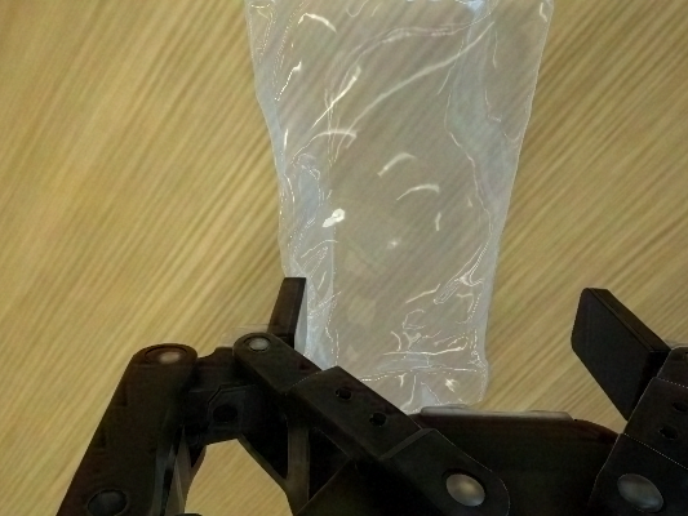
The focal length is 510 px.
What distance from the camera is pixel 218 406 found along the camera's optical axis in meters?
0.110

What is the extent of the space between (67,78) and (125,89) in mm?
22

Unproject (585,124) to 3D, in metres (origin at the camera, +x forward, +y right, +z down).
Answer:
(0.204, 0.097, -0.053)

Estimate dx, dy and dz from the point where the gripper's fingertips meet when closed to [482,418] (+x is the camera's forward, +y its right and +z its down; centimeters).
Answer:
(-7.6, -0.4, 1.9)

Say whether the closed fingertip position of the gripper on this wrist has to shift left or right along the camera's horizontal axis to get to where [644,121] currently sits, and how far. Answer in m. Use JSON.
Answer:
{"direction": "right", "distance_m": 0.090}

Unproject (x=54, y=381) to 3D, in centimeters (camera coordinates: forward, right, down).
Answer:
(24.8, -14.1, 6.0)

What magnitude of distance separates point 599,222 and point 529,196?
0.111 feet

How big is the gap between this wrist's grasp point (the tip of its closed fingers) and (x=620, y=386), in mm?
62

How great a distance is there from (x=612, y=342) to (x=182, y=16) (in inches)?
7.09

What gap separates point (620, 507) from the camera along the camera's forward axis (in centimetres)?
7.1

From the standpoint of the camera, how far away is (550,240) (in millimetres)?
223

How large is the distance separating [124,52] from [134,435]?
15.7cm

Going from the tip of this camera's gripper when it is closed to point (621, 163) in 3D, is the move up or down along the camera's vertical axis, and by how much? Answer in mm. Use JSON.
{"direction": "up", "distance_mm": 51}

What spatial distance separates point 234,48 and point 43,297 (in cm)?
14.1

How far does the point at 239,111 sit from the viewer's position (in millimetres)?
200

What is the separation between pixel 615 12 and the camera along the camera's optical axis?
18.8cm

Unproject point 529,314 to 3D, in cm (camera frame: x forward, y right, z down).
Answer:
(23.7, 8.6, 2.6)

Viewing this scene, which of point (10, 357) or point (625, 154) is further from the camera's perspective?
point (10, 357)

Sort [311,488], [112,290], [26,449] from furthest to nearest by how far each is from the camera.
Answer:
[26,449], [112,290], [311,488]

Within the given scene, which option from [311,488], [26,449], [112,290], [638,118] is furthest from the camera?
[26,449]

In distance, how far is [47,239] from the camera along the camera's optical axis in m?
0.220

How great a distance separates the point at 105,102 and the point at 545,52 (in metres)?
0.170

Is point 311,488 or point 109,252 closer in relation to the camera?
point 311,488

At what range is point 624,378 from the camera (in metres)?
0.133

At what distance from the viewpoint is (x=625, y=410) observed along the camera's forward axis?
0.132m

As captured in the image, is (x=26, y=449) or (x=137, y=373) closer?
(x=137, y=373)

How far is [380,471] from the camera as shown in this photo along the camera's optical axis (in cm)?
7.9
